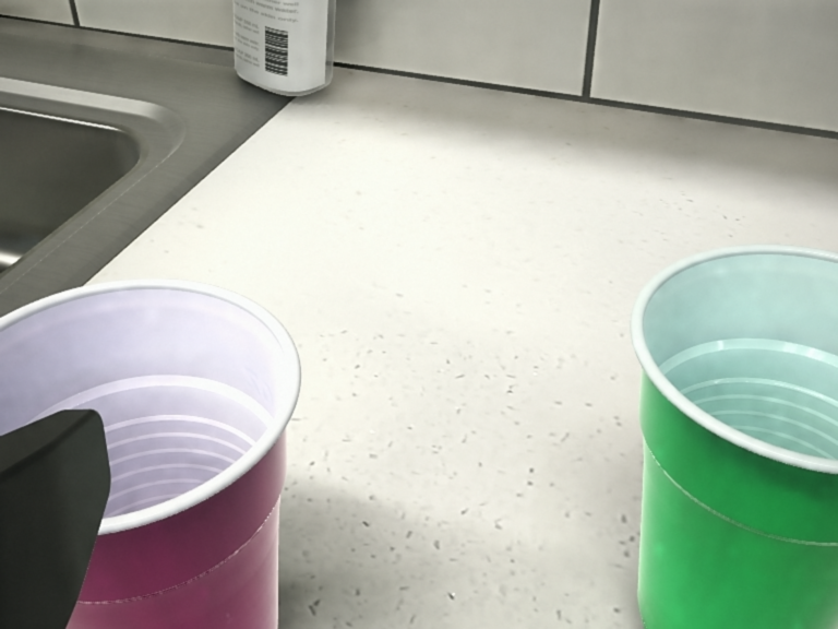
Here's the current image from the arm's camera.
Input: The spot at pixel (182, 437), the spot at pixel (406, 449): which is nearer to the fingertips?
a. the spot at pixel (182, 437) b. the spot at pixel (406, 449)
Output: a. the spot at pixel (182, 437)
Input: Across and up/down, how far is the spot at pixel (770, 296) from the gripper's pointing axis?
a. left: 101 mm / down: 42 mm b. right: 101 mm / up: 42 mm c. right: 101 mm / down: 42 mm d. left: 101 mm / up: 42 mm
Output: c. right: 101 mm / down: 42 mm
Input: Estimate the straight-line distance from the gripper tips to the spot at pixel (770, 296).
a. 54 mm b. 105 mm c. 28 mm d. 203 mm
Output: d. 203 mm
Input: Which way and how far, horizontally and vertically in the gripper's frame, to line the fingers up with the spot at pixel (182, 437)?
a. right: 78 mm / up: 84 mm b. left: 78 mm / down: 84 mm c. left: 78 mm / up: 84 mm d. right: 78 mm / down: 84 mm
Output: b. left: 78 mm / down: 84 mm
